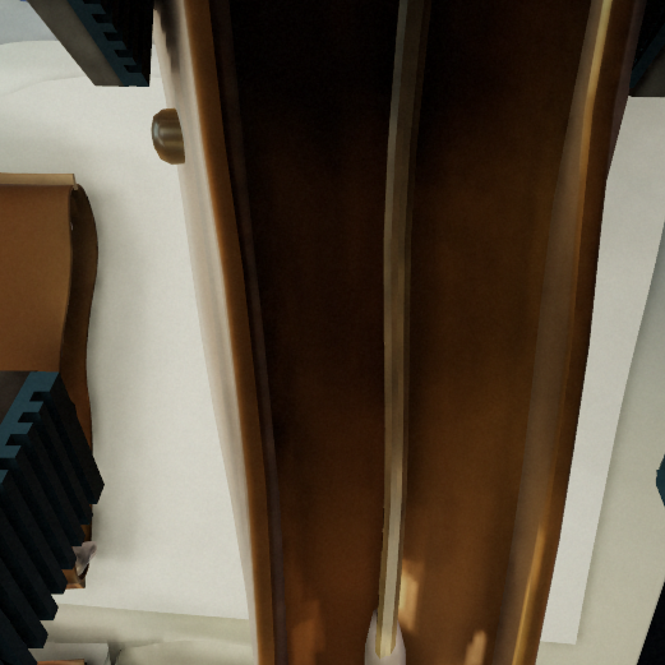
> Is the surface at x=558, y=59 positioned to the left or right of the gripper in this frame?
1. right 2. left
1
> sideways offset the surface at x=301, y=226 vs gripper
Report lengths in inches.
0.5 inches to the left
> Is the surface at x=546, y=216 left or right of the gripper, and by how much?
1. 1.1 inches to the left 2. 1.1 inches to the right
2
